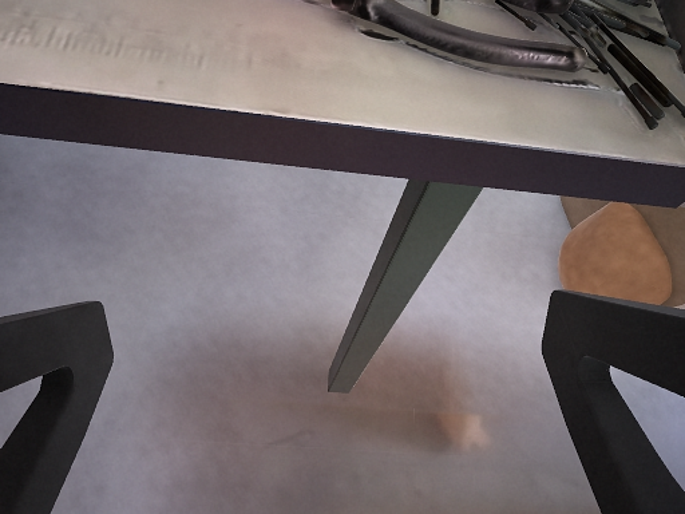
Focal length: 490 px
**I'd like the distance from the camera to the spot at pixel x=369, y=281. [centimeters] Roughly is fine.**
53 centimeters or so.

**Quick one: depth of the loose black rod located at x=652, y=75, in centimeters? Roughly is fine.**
The loose black rod located at x=652, y=75 sits about 22 centimeters away.

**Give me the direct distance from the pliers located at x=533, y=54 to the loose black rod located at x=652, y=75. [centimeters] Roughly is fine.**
6 centimeters or so.

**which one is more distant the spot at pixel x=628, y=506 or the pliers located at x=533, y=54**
The pliers located at x=533, y=54 is further away.

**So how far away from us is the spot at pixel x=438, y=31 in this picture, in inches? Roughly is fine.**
It's 8 inches away.

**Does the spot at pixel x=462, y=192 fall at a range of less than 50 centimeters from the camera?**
yes

